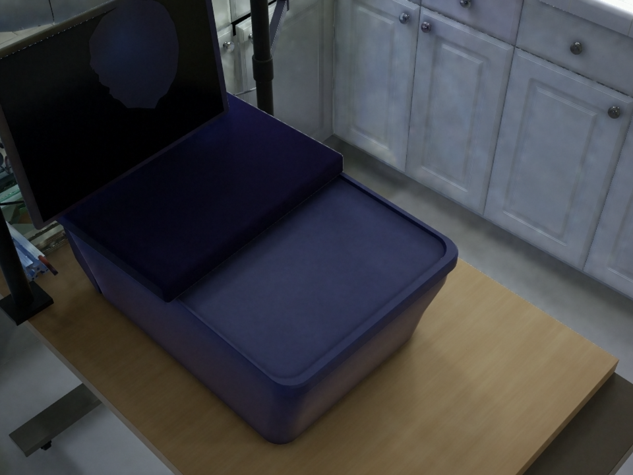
I'd like the distance from the camera to the base cabinet door seen at [366, 75]. Answer: 2.65m
Work out whether pixel [589, 253] or pixel [377, 405] is the more distant one. Answer: Pixel [589, 253]
Hey, which is nearer the camera, pixel [49, 150] or pixel [518, 95]? Answer: Pixel [49, 150]
Please report the distance between the lens and pixel [41, 11]. Answer: 1.39m
distance camera the laptop seen at [84, 100] Answer: 1.18m
Find the distance between pixel [147, 93] and the camera. Answer: 1.25m
The base cabinet door seen at [366, 75] and the laptop seen at [84, 100]: distance? Answer: 1.57m
